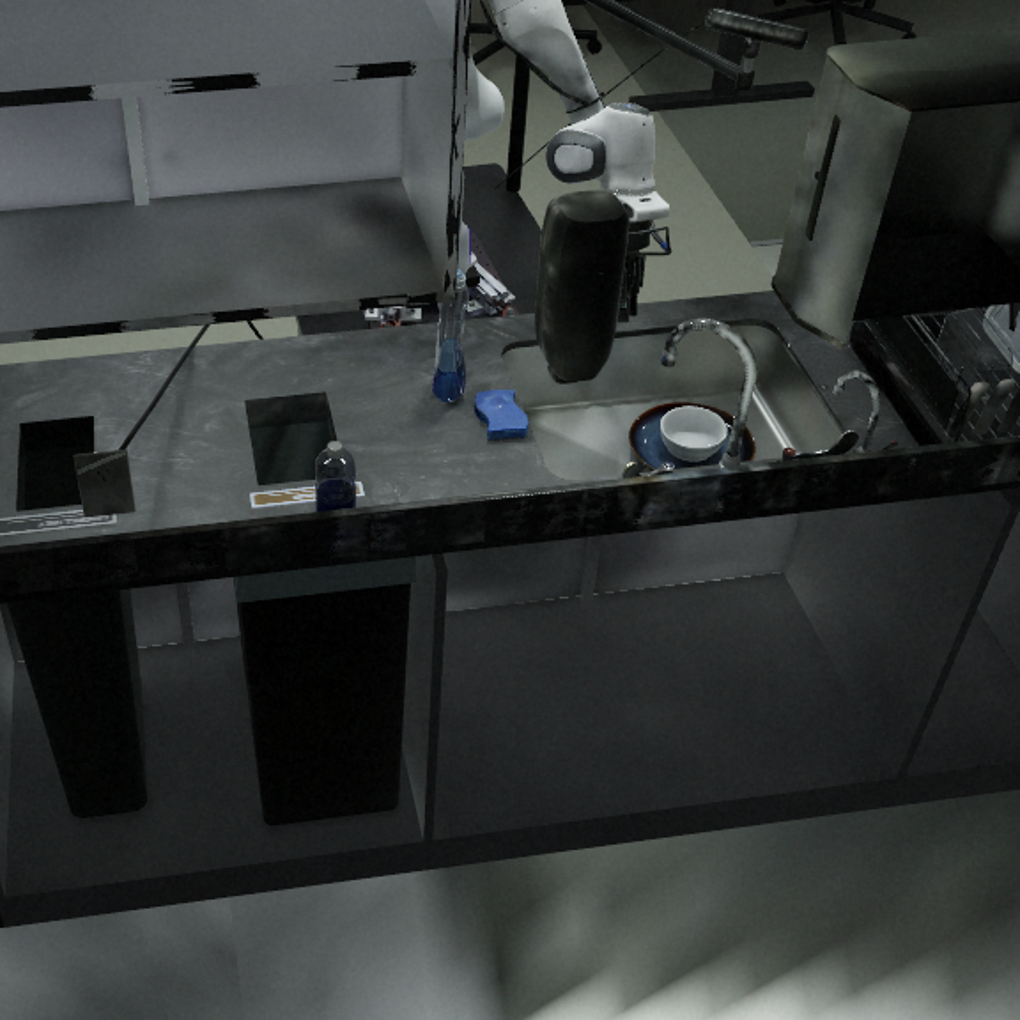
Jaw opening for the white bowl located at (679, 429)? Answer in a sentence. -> I'd put it at 0.12 metres.
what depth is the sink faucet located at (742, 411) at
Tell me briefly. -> Somewhere near 2.11 metres.
